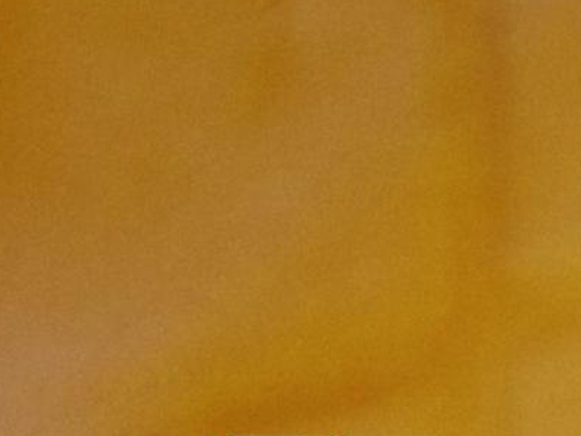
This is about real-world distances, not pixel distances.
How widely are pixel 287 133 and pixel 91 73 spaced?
0.112 meters

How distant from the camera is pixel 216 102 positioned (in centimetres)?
48.6

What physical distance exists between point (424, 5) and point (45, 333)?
236mm

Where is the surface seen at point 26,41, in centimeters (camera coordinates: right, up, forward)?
(-13.8, 9.2, 52.4)

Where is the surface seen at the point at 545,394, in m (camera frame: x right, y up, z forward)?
(0.104, -0.072, 0.406)

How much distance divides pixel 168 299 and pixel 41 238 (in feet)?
0.247

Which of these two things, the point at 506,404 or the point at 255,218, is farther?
the point at 255,218

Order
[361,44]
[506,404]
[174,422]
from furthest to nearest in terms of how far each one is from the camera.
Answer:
[361,44], [174,422], [506,404]

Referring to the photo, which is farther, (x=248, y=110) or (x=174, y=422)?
(x=248, y=110)

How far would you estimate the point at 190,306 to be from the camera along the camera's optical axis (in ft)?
1.492

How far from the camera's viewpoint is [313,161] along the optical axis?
464 mm

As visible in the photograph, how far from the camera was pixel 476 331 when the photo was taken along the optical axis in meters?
0.421

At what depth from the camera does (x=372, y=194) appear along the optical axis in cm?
45.2

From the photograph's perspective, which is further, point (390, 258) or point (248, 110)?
point (248, 110)

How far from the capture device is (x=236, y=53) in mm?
492

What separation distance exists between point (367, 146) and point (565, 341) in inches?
4.88

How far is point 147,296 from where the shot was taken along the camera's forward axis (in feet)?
1.514

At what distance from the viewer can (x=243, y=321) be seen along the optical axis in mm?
447

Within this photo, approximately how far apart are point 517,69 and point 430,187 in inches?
2.62

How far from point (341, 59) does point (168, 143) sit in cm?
9.2

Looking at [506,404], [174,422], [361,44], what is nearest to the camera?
[506,404]

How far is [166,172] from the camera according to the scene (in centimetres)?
48.0

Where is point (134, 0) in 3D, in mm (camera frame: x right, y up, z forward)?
(-80, 111, 516)
